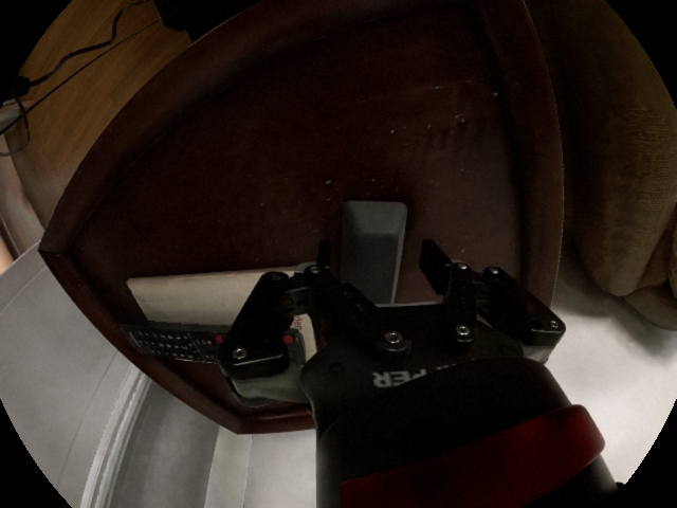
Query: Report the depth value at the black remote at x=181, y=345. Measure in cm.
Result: I'd estimate 20 centimetres.
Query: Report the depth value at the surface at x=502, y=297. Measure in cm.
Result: I'd estimate 12 centimetres.
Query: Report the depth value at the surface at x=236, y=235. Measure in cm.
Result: I'd estimate 18 centimetres.
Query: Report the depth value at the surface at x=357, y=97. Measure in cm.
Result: I'd estimate 14 centimetres.
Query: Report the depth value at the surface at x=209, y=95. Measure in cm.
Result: I'd estimate 12 centimetres.
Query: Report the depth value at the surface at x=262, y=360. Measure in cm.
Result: I'd estimate 7 centimetres.
